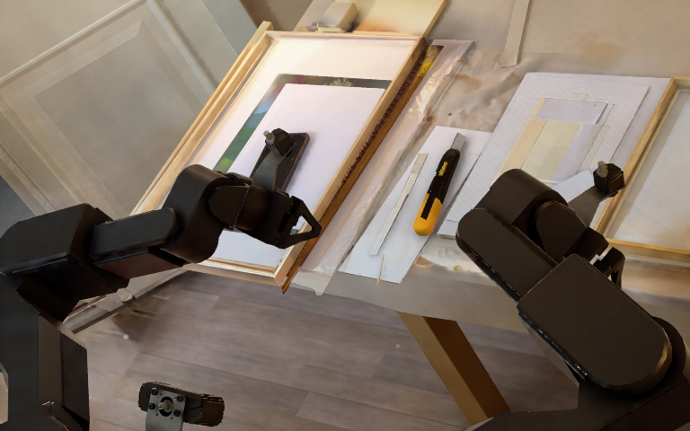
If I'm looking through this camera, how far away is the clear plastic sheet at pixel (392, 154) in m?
2.05 meters
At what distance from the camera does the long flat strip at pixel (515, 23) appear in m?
2.13 meters
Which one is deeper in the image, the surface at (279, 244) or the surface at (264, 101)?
the surface at (264, 101)
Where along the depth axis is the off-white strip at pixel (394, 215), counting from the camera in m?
1.96 meters
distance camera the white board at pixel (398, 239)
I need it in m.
1.93 meters
